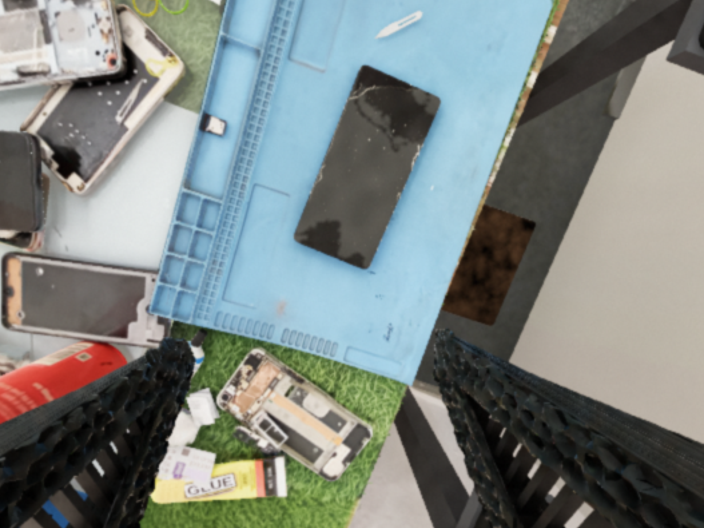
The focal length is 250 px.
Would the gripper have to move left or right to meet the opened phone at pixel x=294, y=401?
Left.
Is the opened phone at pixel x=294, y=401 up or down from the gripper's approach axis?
Down.
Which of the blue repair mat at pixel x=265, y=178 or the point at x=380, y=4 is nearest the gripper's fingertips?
The blue repair mat.
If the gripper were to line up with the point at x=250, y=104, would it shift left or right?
Left.
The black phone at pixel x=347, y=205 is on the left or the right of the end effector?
Right.
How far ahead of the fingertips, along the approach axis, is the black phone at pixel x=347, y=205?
14.8 centimeters.
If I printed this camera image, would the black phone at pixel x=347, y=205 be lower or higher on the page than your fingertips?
Higher.
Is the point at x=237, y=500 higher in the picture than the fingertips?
No.
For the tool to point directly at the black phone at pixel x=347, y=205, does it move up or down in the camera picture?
Up.
